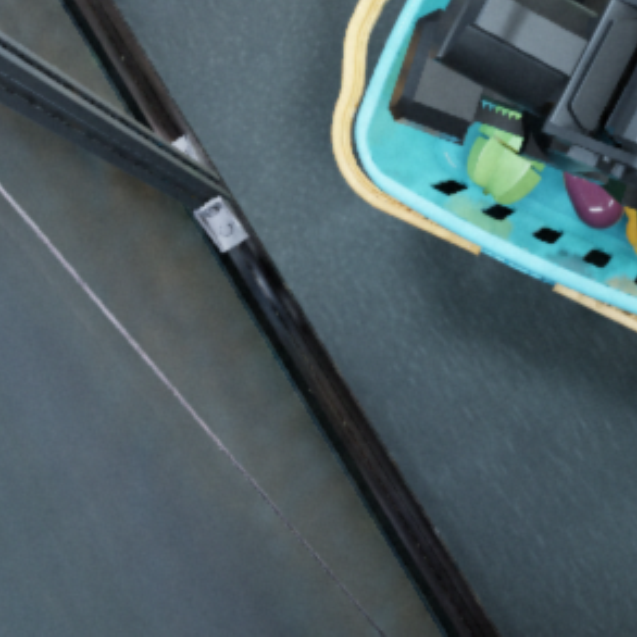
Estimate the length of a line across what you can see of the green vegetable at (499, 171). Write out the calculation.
True span ≈ 4.3 cm
Edges: (471, 147), (525, 194)
Span in pixels = √((525 − 471)² + (194 − 147)²) = 72 px
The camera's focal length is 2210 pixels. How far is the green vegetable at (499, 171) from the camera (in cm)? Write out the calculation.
Depth = focal length × true span ÷ span in pixels = 2210 × 4.3 ÷ 72 = 132.0 cm
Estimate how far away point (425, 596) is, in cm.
133.1
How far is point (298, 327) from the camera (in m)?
1.34
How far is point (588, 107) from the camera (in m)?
1.03
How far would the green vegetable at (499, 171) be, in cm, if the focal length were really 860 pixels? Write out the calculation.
Depth = focal length × true span ÷ span in pixels = 860 × 4.3 ÷ 72 = 51.4 cm
